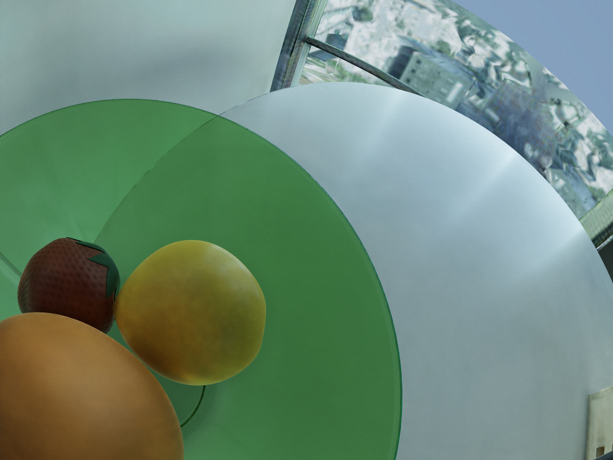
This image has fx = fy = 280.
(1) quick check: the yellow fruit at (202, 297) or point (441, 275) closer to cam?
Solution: The yellow fruit at (202, 297).
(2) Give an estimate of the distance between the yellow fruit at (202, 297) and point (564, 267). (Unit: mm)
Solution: 458 millimetres.
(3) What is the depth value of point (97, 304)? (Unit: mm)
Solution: 75 millimetres.
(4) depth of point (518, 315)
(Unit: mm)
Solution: 192 millimetres.
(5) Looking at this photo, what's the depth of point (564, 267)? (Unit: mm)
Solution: 278 millimetres.
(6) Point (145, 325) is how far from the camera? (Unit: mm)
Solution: 71 millimetres.
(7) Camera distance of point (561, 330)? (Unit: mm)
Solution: 202 millimetres.
